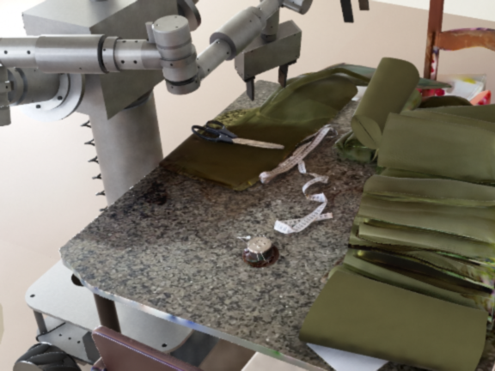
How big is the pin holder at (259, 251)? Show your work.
True size ≈ 6.4 cm
Edges: (251, 238), (266, 266)
Size in pixels = √((266 − 251)² + (266 − 238)²) = 32 px
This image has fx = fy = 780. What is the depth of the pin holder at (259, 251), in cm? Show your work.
Distance from the camera = focal length × true size ÷ size in pixels = 780 × 6.4 ÷ 32 = 156.0 cm
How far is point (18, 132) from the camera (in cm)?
334.6
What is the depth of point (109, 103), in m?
1.662
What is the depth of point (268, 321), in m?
1.387
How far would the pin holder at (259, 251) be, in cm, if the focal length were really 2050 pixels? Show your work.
Distance from the camera = focal length × true size ÷ size in pixels = 2050 × 6.4 ÷ 32 = 410.0 cm
